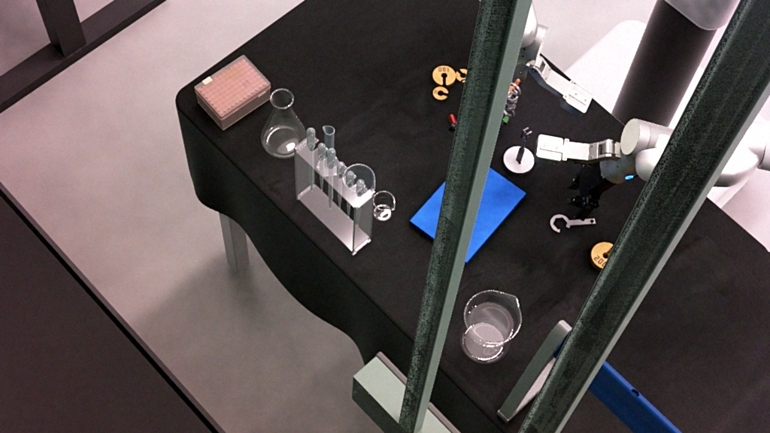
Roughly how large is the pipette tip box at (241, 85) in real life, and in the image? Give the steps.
Actual size ≈ 12.5 cm
Edges: (205, 110), (261, 72)
Apparent size = sqrt((261 - 205)^2 + (110 - 72)^2) = 68 px
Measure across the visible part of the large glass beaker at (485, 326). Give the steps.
Actual size ≈ 8.5 cm
Edges: (464, 321), (516, 333)
Apparent size = sqrt((516 - 464)^2 + (333 - 321)^2) = 53 px
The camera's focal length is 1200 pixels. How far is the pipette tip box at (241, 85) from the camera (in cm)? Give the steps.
Depth = focal length * actual size / apparent size = 1200 * 12.5 / 68 = 220.6 cm
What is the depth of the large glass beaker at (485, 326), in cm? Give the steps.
Depth = focal length * actual size / apparent size = 1200 * 8.5 / 53 = 192.5 cm
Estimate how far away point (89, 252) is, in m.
2.89
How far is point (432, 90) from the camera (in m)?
2.26
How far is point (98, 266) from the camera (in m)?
2.88
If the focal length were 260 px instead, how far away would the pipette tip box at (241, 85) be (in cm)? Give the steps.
Depth = focal length * actual size / apparent size = 260 * 12.5 / 68 = 47.8 cm
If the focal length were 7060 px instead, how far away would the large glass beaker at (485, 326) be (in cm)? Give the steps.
Depth = focal length * actual size / apparent size = 7060 * 8.5 / 53 = 1132.3 cm
